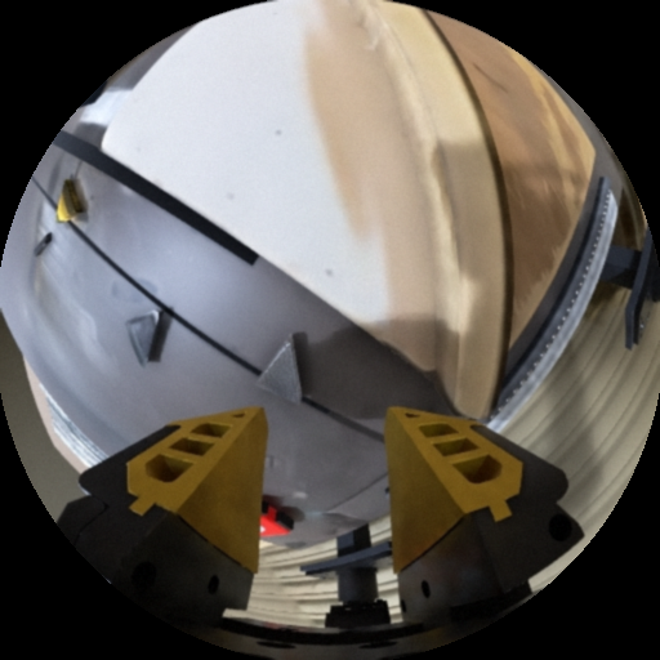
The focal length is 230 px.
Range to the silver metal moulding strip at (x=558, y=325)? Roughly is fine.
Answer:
Maybe 0.10 meters.
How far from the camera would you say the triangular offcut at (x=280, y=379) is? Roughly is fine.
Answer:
0.11 meters or so.
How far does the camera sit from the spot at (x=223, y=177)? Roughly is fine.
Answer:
0.07 meters.
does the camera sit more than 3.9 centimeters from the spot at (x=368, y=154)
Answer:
Yes
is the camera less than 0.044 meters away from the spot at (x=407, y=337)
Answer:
No
